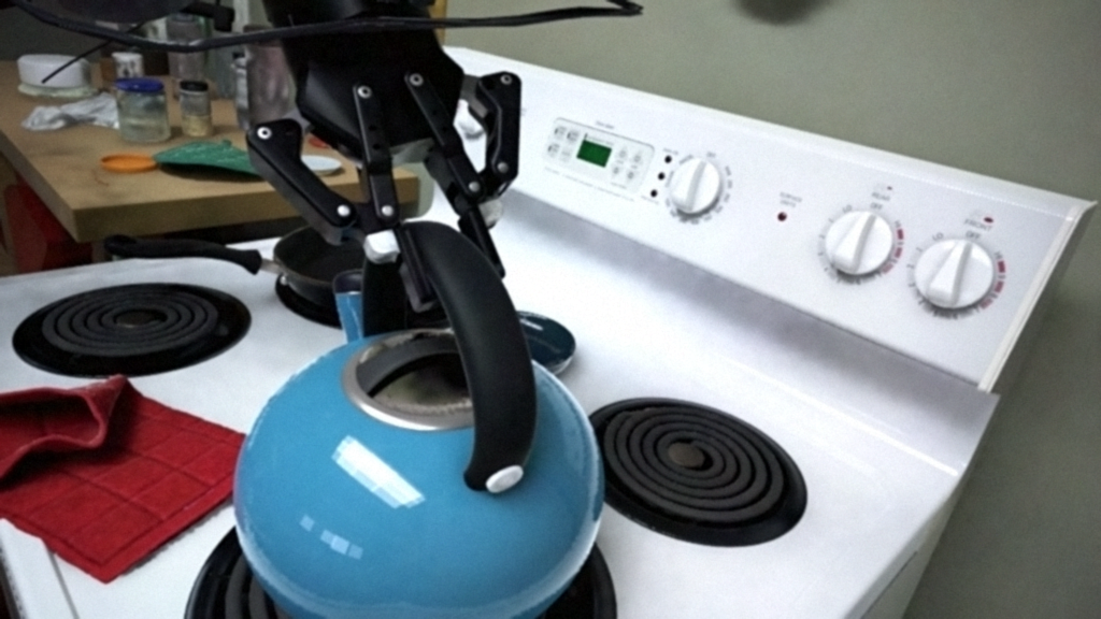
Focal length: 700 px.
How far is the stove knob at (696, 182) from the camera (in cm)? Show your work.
Physical size ≈ 5.0 cm
Endpoints: (683, 210), (707, 162)
Size in the image = √((707 − 683)² + (210 − 162)²) = 54 px
Distance from the camera = focal length × physical size / size in the image = 700 × 5.0 / 54 = 64.8 cm
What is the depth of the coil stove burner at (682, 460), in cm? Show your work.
Physical size ≈ 14.1 cm
Endpoints: (604, 441), (781, 485)
Size in the image = √((781 − 604)² + (485 − 441)²) = 182 px
Distance from the camera = focal length × physical size / size in the image = 700 × 14.1 / 182 = 54.2 cm
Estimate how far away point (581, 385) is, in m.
0.664
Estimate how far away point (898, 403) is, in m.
0.608
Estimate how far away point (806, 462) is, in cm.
59.5
